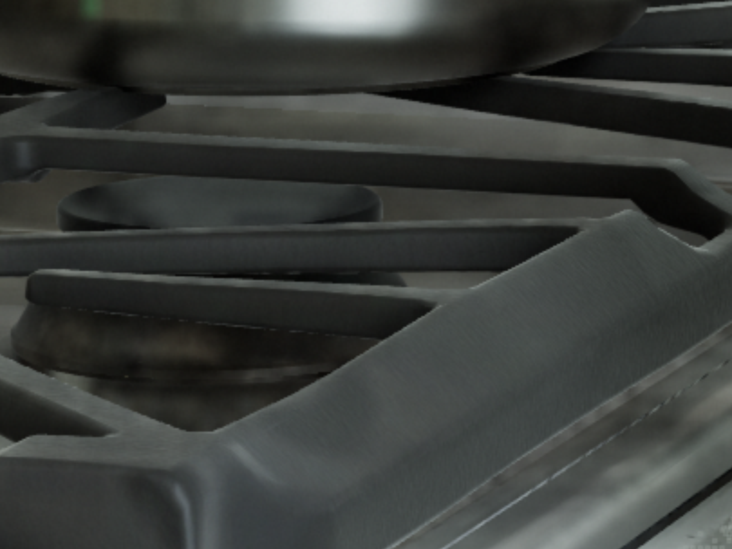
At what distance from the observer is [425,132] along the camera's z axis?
1288mm

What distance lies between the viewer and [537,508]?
35.45 inches

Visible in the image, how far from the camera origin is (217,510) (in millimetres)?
772

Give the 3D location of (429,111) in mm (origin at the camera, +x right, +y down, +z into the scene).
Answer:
(15, -38, 1303)

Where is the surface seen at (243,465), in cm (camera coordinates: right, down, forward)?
(-1.7, 2.7, 78.1)

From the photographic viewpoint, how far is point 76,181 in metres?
1.316

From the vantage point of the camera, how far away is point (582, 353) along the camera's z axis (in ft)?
2.951

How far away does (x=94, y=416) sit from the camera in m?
0.799

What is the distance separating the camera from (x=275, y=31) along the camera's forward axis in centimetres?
107.0

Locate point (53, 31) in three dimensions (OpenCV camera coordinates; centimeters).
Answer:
(-6.0, -4.7, 108.2)

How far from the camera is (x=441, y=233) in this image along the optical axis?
3.096ft

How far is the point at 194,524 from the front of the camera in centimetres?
76.6
